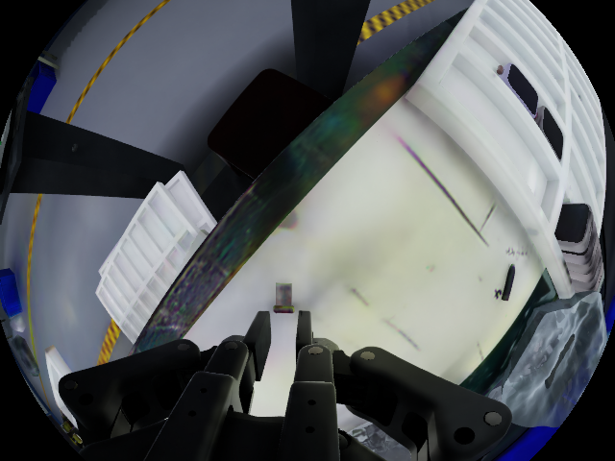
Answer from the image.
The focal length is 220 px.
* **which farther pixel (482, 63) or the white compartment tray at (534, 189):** white compartment tray at (534, 189)
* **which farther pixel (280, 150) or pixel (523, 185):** pixel (280, 150)
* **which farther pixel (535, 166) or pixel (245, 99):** pixel (245, 99)
